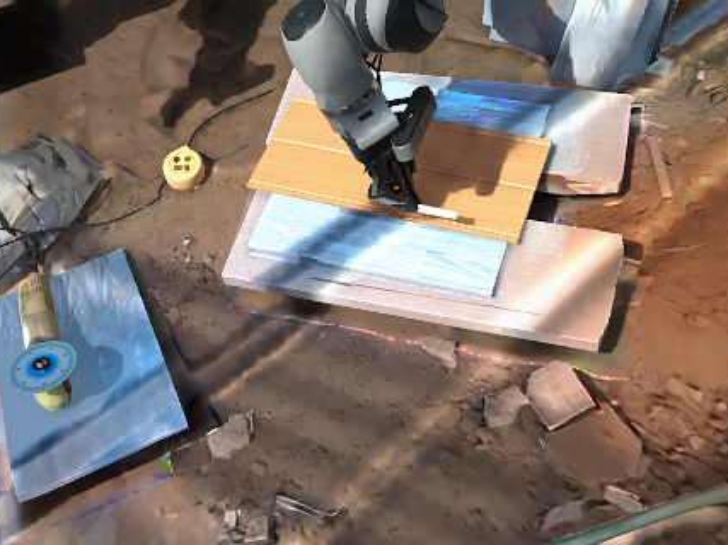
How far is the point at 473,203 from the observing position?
64.18 inches

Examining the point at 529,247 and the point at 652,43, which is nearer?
the point at 529,247

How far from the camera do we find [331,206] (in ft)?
5.478

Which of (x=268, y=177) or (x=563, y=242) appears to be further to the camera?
(x=268, y=177)

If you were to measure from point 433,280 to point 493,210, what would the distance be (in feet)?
0.510

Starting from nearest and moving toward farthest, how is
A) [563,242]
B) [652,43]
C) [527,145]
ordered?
[563,242], [527,145], [652,43]

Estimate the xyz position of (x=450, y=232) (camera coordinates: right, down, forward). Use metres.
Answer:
(0.135, -0.062, 1.611)

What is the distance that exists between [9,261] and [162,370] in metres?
0.374

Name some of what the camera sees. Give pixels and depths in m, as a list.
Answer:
- angle grinder (53, 385): 1.478 m
- light blue board (355, 240): 1.623 m
- beige slab (573, 264): 1.558 m
- flat brown stone (600, 457): 1.437 m
- pale rectangular slab (583, 123): 1.732 m
- pinkish shard (565, 387): 1.506 m

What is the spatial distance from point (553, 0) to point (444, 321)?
0.704 m

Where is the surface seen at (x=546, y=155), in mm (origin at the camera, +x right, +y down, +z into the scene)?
(293, -188, 1669)

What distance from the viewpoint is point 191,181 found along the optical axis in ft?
5.930

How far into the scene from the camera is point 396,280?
5.214 ft

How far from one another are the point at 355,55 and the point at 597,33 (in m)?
0.653

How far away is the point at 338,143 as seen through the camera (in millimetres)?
1739

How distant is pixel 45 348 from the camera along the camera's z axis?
1.534m

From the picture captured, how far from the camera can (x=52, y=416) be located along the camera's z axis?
155.1 centimetres

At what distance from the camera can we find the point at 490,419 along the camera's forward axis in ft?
4.907
